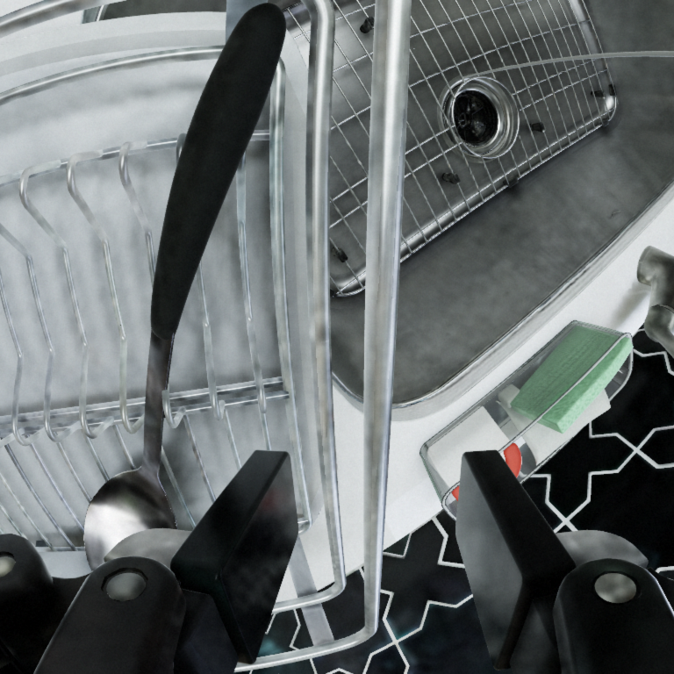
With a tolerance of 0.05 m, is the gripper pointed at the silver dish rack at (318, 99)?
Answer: no
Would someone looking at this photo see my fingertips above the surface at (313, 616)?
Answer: Yes.
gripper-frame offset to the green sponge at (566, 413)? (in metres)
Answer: The hand-frame displacement from the fingertips to the green sponge at (566, 413) is 0.141 m to the right, 0.050 m down and 0.177 m forward.
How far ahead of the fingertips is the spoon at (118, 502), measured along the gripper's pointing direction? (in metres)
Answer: The along-axis distance from the fingertips to the spoon at (118, 502) works out to 0.099 m.
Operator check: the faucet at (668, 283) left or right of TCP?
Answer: Compared with the jaws, the faucet at (668, 283) is off to the right.
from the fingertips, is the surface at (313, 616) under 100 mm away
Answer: no
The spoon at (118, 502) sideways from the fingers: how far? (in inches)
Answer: The side-to-side move that centers the gripper on the spoon at (118, 502) is 6.8 in to the left.
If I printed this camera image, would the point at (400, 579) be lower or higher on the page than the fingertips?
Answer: In the camera image, the point at (400, 579) appears lower than the fingertips.
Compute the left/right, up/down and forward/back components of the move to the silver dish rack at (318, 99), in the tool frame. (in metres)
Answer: The fingertips will meet the silver dish rack at (318, 99) after a gripper-frame move of 0.020 m to the left, 0.104 m up and 0.044 m forward.
